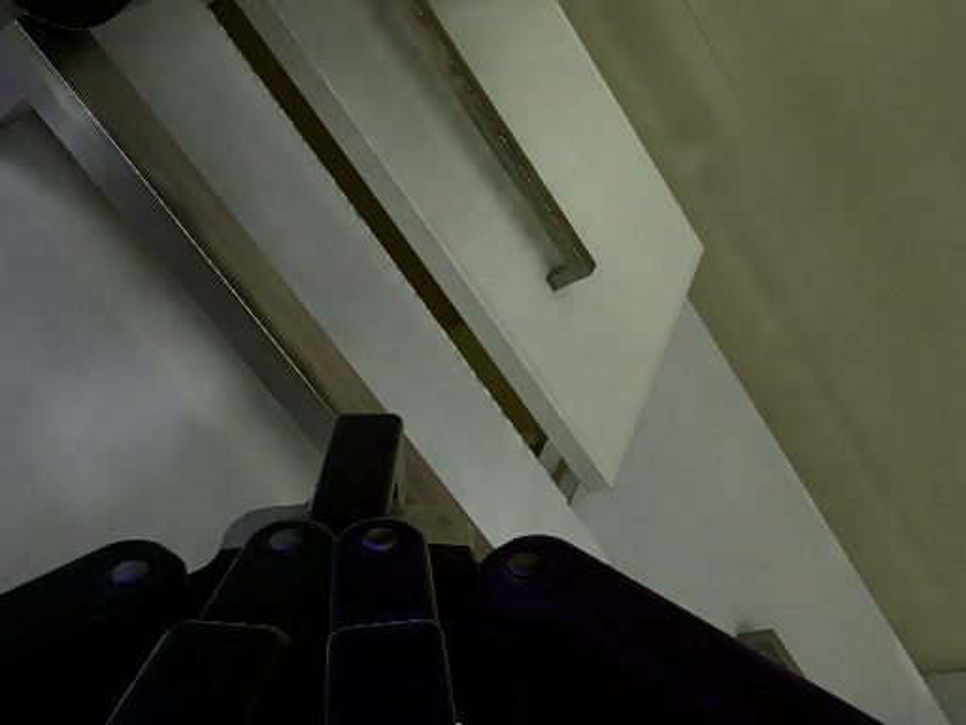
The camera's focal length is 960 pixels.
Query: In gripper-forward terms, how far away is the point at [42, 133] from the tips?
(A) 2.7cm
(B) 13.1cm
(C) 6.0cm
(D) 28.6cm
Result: (C)
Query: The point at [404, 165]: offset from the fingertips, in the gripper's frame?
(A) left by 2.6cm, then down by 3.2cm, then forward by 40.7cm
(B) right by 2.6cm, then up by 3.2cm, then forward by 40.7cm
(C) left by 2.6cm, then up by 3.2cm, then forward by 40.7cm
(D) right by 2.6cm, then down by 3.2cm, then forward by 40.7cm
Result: (A)
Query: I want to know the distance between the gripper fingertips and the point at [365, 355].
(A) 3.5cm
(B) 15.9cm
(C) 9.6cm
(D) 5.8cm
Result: (C)
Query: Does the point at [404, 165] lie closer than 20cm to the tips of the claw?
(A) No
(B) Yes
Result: (A)
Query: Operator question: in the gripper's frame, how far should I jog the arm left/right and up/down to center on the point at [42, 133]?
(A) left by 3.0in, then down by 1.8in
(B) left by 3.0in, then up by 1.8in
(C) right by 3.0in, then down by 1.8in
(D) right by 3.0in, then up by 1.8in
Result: (B)
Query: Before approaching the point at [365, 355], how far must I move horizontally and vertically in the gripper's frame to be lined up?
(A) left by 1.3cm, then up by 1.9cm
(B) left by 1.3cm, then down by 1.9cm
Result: (B)
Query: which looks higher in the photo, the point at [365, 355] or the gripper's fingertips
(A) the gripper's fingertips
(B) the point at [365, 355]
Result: (B)
